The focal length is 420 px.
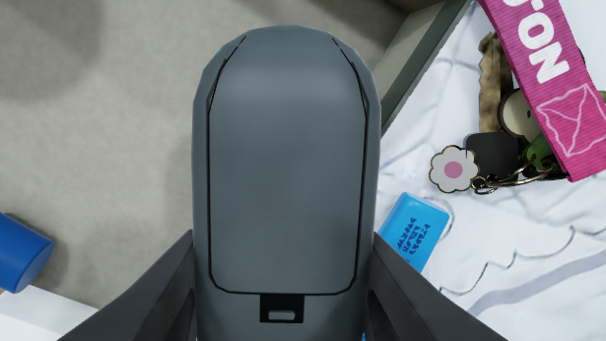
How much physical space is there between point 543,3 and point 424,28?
4.7 cm

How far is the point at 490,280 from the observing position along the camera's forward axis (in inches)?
7.88

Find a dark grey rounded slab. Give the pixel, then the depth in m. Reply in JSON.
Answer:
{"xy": [257, 303], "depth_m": 0.096}

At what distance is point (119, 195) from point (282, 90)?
12.4cm

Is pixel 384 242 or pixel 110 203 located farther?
pixel 110 203

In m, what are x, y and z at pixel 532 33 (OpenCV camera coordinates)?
(0.078, -0.047, 0.150)

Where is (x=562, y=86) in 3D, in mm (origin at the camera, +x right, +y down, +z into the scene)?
(89, -29, 153)

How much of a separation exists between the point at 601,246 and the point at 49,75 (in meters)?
0.248

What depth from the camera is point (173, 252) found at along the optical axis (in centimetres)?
9.1

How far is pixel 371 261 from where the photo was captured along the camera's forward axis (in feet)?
0.327

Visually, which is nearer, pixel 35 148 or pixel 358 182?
pixel 358 182

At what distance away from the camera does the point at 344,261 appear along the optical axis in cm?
9.5

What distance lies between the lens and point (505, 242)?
0.196 m

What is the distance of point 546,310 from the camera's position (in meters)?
0.205

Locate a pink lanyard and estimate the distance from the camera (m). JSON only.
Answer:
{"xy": [567, 134], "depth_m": 0.153}

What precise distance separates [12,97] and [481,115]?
191 millimetres

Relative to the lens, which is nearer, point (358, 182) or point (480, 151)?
point (358, 182)

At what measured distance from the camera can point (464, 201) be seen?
0.190 m

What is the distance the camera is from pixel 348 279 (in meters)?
0.097
